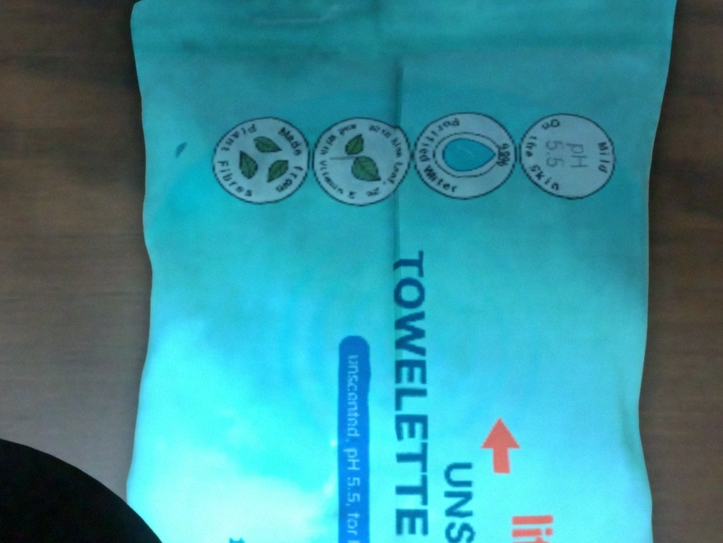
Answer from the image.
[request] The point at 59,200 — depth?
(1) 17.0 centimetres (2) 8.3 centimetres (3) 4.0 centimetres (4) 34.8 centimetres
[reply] 1
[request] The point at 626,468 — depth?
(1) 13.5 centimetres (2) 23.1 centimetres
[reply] 1
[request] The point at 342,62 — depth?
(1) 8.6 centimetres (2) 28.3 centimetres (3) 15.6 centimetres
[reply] 3
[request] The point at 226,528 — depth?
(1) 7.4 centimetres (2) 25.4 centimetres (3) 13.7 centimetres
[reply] 3
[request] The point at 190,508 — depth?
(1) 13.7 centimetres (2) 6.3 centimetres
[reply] 1
